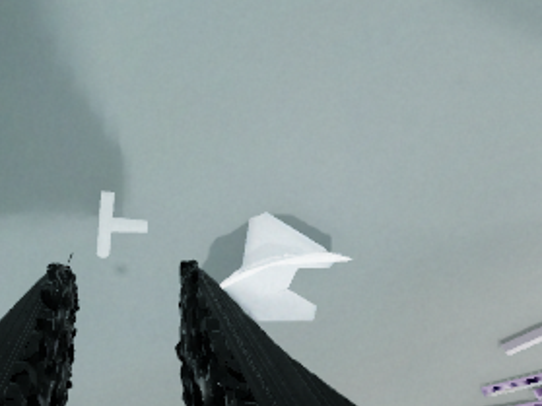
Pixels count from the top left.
From the viewpoint of this photo, the spot at (45, 331) is 6.4 cm away.
The vector from the spot at (59, 381) to the white paper scrap @ (272, 243) has a length of 6.2 cm.
Between the white paper scrap @ (272, 243) and the spot at (59, 381), the nearer to the camera turns out to be the spot at (59, 381).
The direct distance between the spot at (307, 247) and the spot at (22, 313) works out to 7.3 cm.
The spot at (307, 247) appears at a camera distance of 12.3 cm.
Measured from the camera, the spot at (57, 270) is 7.7 cm away.
The spot at (249, 278) lies at roughly 13.4 cm from the camera.
Of the spot at (251, 234) and the spot at (22, 313), the more remote from the camera is the spot at (251, 234).
